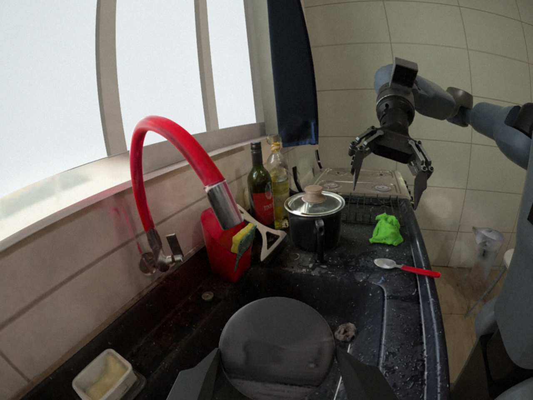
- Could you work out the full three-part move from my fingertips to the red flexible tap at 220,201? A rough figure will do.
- left 5 cm / up 9 cm / forward 10 cm
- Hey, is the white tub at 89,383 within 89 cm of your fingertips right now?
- yes
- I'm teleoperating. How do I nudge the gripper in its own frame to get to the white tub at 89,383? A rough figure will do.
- left 31 cm / down 23 cm / forward 11 cm
